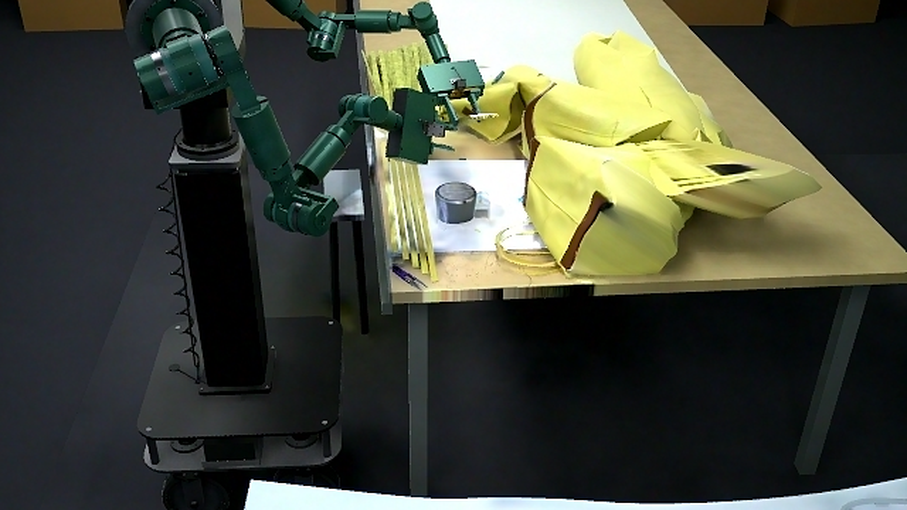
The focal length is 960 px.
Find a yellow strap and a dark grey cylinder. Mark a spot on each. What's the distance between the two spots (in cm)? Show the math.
Yellow strap: pixel (391, 223), depth ~ 234.7 cm
Dark grey cylinder: pixel (457, 203), depth ~ 231.2 cm
Difference across the image ~ 16.5 cm
Depth difference = 234.7 - 231.2 = 3.5 cm
Straight-line distance = sqrt(difference across the image**2 + depth difference**2) = sqrt(16.5**2 + 3.5**2) = 16.9 cm
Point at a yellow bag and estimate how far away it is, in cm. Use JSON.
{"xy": [618, 218], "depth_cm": 209.1}
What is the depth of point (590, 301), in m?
3.40
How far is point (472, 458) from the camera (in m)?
2.73
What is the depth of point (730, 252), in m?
2.26
